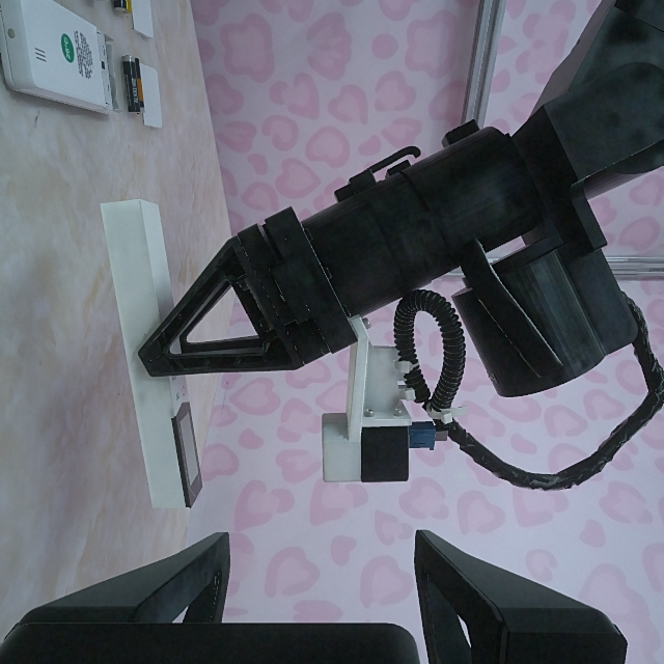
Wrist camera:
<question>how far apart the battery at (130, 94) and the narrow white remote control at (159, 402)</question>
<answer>0.307 m</answer>
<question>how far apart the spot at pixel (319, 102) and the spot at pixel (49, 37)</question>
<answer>0.570 m</answer>
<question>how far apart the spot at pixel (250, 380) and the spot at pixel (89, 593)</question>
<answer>0.738 m</answer>
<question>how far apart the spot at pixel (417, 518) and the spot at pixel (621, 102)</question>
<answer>0.560 m</answer>
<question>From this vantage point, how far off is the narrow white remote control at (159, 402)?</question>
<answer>Looks like 0.271 m.</answer>
